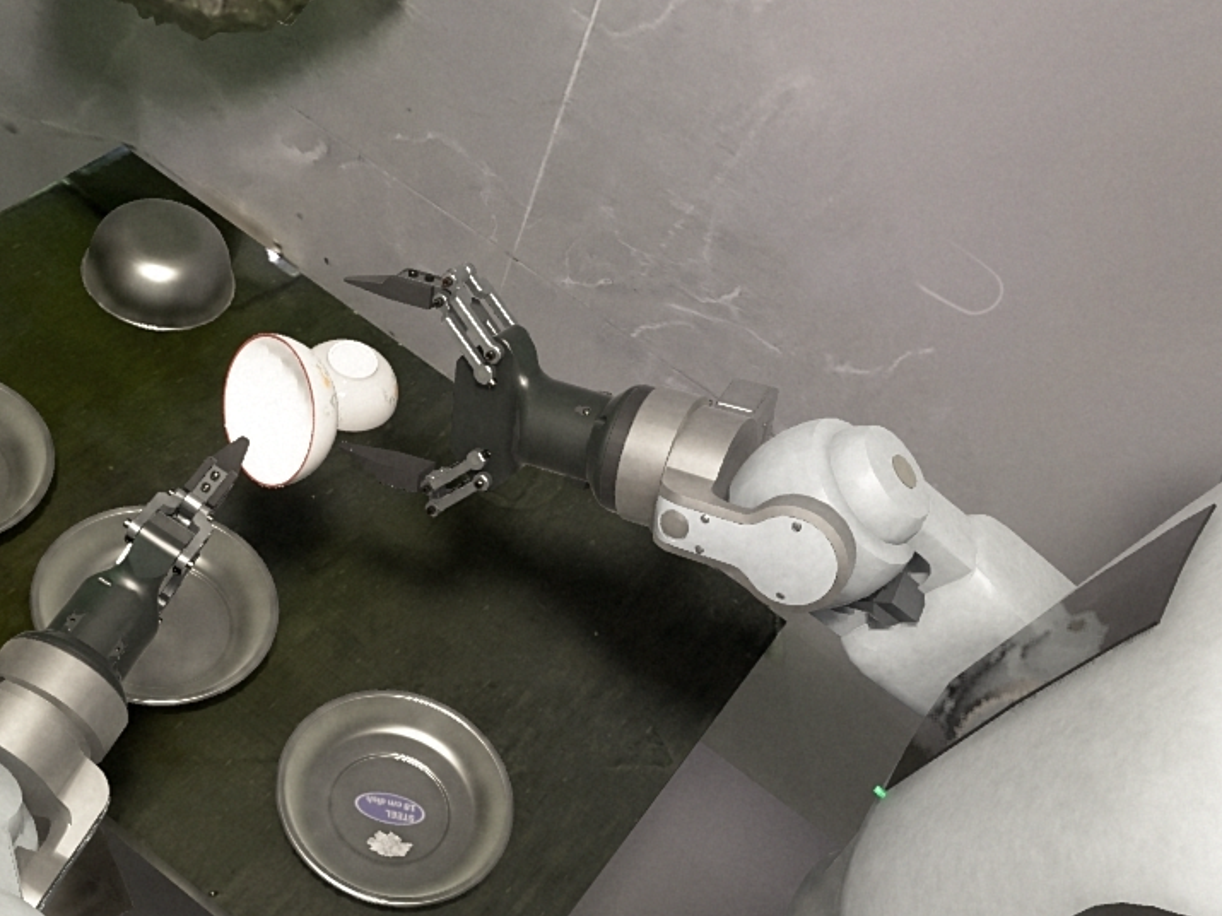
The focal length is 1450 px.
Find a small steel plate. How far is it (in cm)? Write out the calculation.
Position in the image: (428, 775)
Opposite edges: (285, 743), (503, 852)
Span in pixels = √((503 − 285)² + (852 − 743)²) = 244 px
Actual span ≈ 16.2 cm
Distance from the camera = focal length × actual span ÷ span in pixels = 1450 × 16.2 ÷ 244 = 96.3 cm
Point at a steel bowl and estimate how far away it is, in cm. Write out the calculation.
Position in the image: (151, 272)
Opposite edges: (94, 232), (230, 300)
Span in pixels = √((230 − 94)² + (300 − 232)²) = 152 px
Actual span ≈ 12.0 cm
Distance from the camera = focal length × actual span ÷ span in pixels = 1450 × 12.0 ÷ 152 = 114.5 cm
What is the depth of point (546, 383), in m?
0.787
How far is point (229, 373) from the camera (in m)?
0.855
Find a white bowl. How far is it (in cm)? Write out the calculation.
Position in the image: (274, 385)
Opposite edges: (282, 335), (282, 486)
Span in pixels = 486 − 335 = 151 px
Actual span ≈ 8.5 cm
Distance from the camera = focal length × actual span ÷ span in pixels = 1450 × 8.5 ÷ 151 = 81.6 cm
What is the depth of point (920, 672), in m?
0.781
